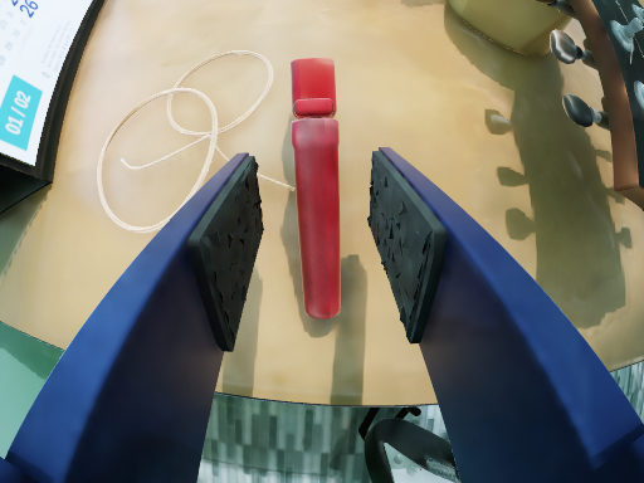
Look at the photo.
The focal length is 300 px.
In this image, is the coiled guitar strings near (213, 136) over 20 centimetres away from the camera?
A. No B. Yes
A.
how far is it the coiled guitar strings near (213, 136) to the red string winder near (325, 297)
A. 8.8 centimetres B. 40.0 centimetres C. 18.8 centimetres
A.
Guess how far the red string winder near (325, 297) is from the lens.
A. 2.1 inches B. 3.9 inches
B.
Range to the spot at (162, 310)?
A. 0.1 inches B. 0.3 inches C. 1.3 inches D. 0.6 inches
C.
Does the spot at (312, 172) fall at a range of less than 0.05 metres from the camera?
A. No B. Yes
A.
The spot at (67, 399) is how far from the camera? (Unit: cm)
1.7 centimetres
